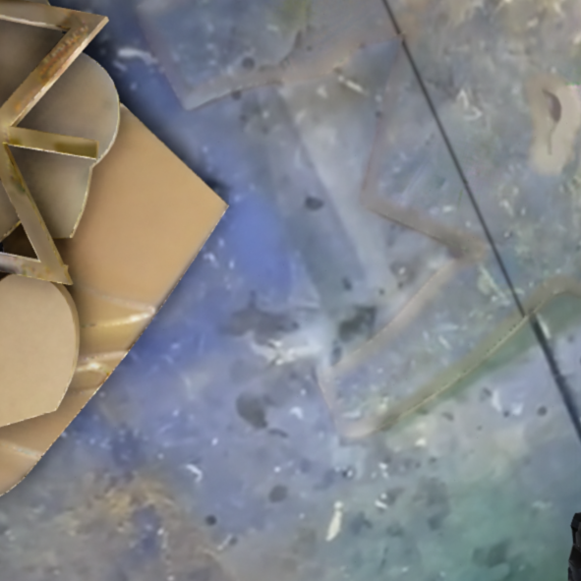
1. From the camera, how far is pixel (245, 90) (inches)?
Close to 9.0 inches.
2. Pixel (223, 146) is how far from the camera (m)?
Looks like 0.231 meters.
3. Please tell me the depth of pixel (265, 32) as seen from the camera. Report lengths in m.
0.229 meters from the camera.
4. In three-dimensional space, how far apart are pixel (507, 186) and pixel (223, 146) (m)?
Just about 0.109 meters.
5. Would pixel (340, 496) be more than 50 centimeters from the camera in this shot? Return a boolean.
false
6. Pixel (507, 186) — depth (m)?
I'd estimate 0.250 meters.
